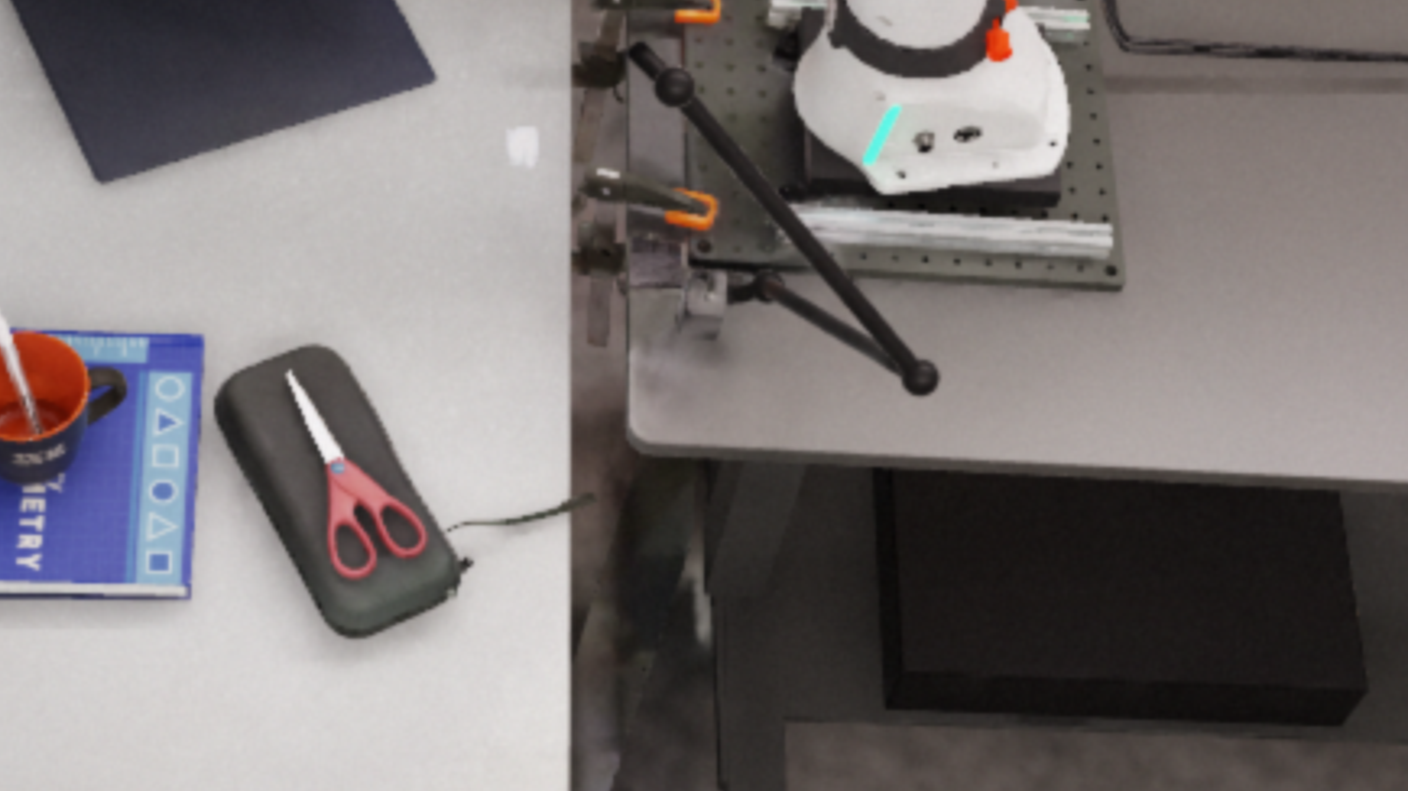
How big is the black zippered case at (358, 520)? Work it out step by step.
Real size ≈ 23.0 cm
Endpoints: (269, 359), (413, 618)
Size in pixels = √((413 - 269)² + (618 - 359)²) = 296 px
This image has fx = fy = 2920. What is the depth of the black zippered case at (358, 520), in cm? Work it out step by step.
Distance from the camera = focal length · real size / size in pixels = 2920 · 23.0 / 296 = 226.9 cm
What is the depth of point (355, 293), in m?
2.300
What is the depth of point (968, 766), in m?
3.008
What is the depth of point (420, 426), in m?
2.247
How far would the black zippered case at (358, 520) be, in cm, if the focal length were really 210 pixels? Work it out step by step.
Distance from the camera = focal length · real size / size in pixels = 210 · 23.0 / 296 = 16.3 cm
